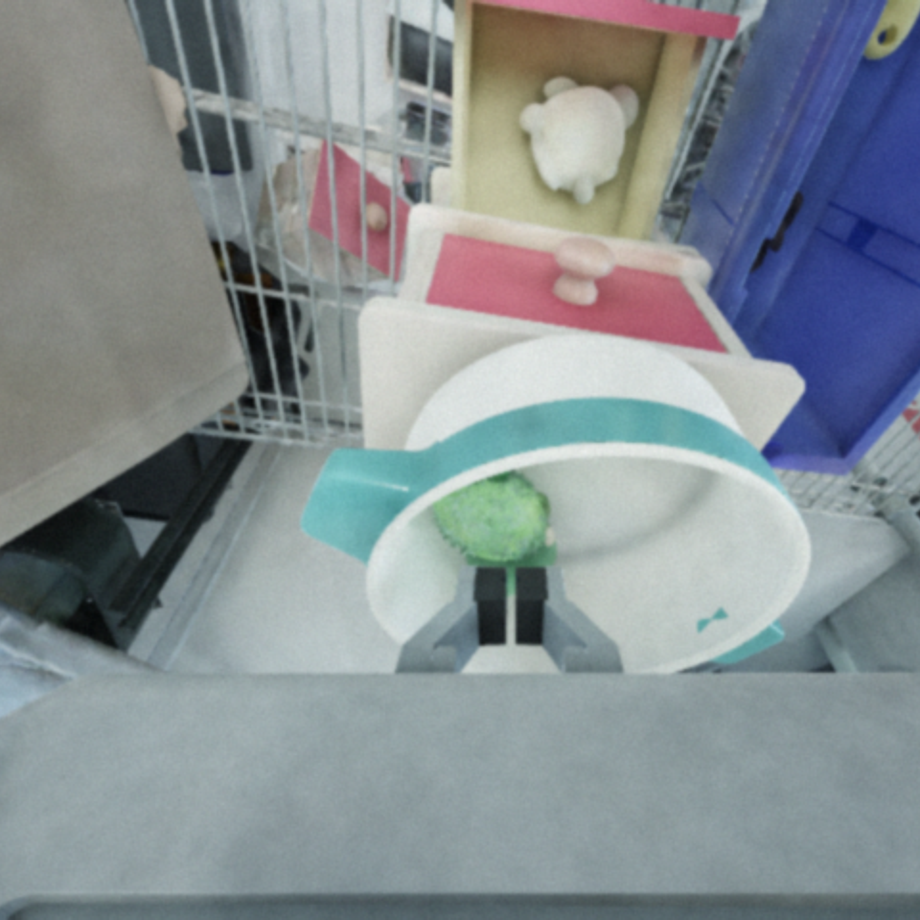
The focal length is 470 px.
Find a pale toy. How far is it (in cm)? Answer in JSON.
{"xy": [570, 161], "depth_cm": 27.0}
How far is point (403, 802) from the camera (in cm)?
7.8
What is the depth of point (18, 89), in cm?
22.3
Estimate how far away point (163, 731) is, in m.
0.088
